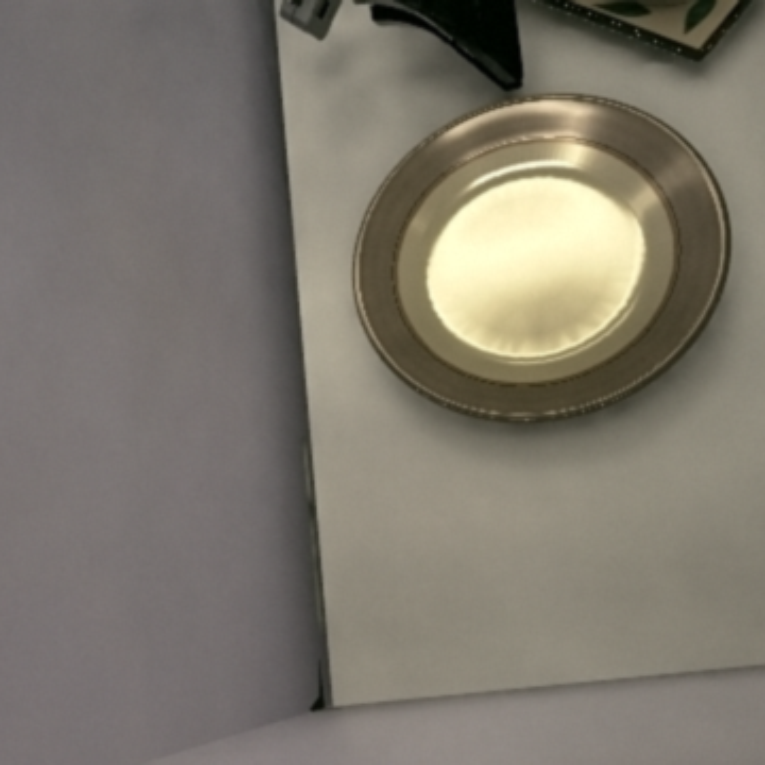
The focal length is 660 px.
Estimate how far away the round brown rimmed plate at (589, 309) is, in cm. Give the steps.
Actual span ≈ 22.5 cm
Edges: (352, 258), (730, 258)
Apparent span = 730 − 352 = 378 px
Depth = focal length × actual span ÷ apparent span = 660 × 22.5 ÷ 378 = 39.3 cm
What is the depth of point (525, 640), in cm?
36.4
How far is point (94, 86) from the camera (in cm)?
33.7
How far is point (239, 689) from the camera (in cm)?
32.4
